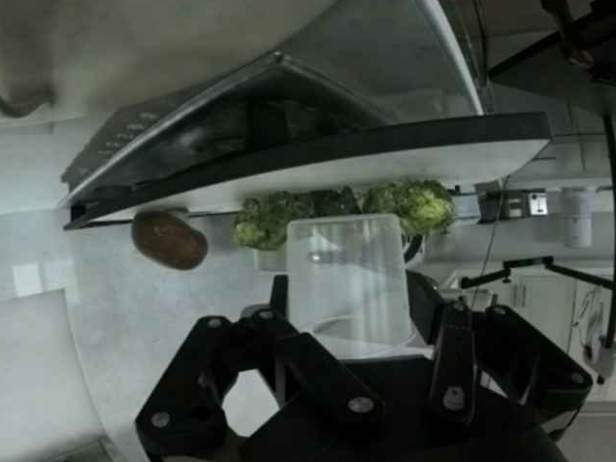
Tell me the gap between the fingertips and the broccoli floret at <256, 225>.
(A) 0.152 m
(B) 0.072 m
(C) 0.318 m
(D) 0.666 m
=> B
Q: in the gripper's frame, how should the end effector translate to align with the green vegetable at <438, 207>?
(A) 0.057 m right, 0.040 m down
(B) 0.057 m left, 0.040 m up
(C) 0.057 m right, 0.040 m up
(D) 0.057 m left, 0.040 m down
=> C
Would moving the gripper 0.04 m in its pointing direction leave it still before the green vegetable at <438, 207>?
(A) No
(B) Yes
=> A
